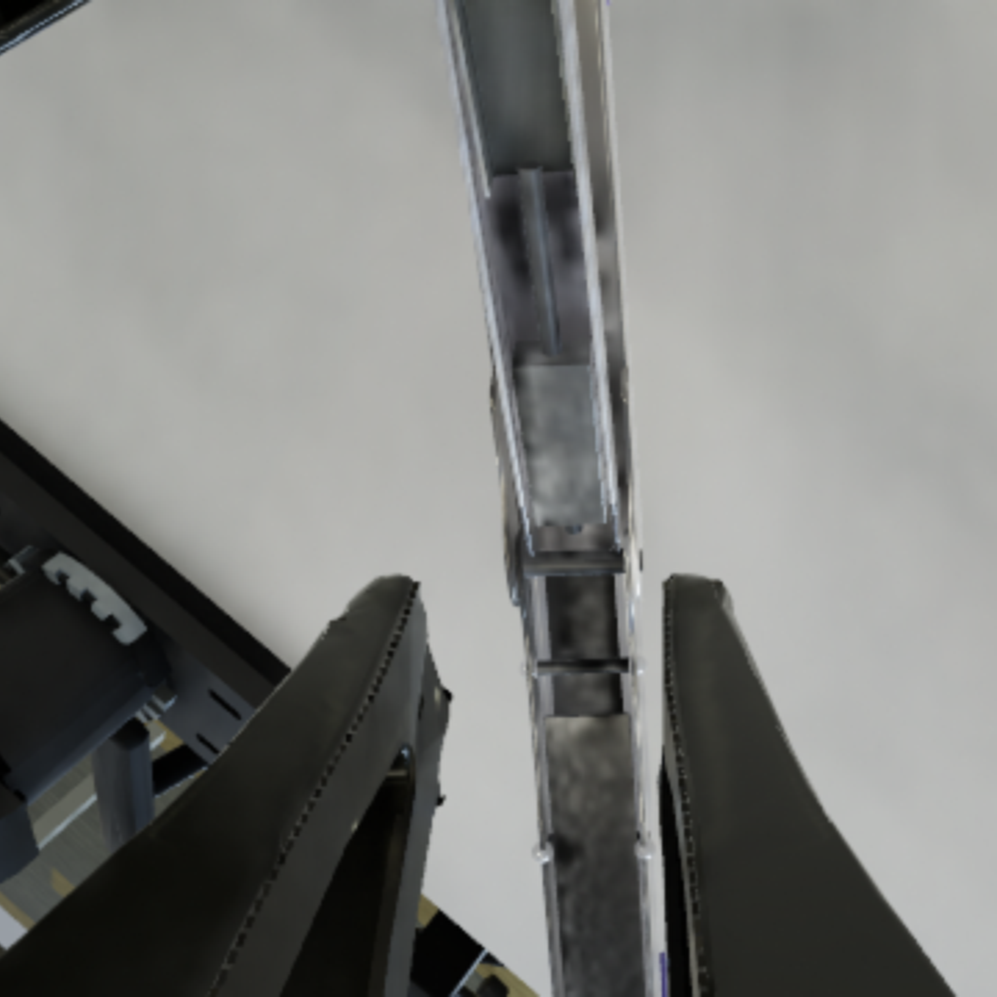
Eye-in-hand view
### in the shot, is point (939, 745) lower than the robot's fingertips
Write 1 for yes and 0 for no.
1.

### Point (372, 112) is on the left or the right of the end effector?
Left, as far as I can tell.

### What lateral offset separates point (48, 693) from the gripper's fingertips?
18.4 centimeters to the left, approximately.

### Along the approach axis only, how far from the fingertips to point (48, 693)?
Approx. 16.2 centimeters.

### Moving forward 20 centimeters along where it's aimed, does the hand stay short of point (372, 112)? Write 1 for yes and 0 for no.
0

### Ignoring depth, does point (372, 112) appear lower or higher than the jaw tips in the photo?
Point (372, 112) is higher in the photo.

